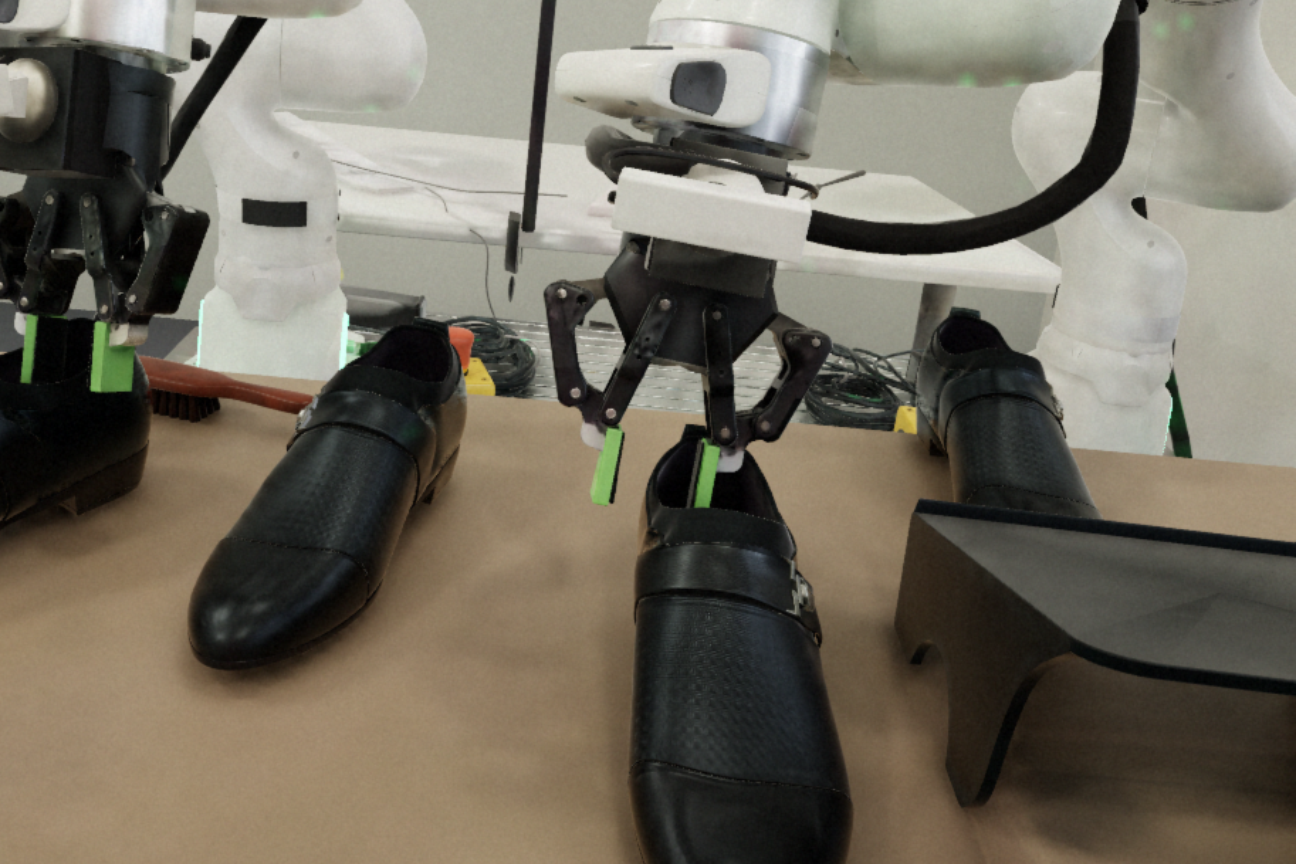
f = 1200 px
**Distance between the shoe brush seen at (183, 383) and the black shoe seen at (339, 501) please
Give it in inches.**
Around 10.0 inches.

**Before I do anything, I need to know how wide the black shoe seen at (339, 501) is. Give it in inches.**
About 3.0 inches across.

